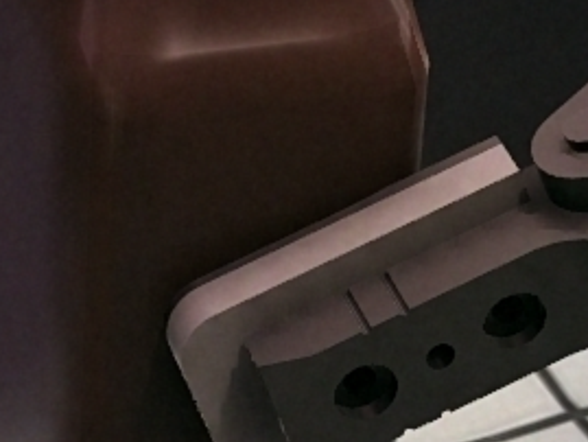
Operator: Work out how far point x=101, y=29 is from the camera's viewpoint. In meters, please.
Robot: 0.403 metres
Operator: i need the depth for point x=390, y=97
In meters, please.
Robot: 0.409 metres
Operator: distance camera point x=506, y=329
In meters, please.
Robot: 0.413 metres
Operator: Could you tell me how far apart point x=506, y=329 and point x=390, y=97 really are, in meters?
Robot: 0.026 metres
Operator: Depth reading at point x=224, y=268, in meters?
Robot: 0.413 metres
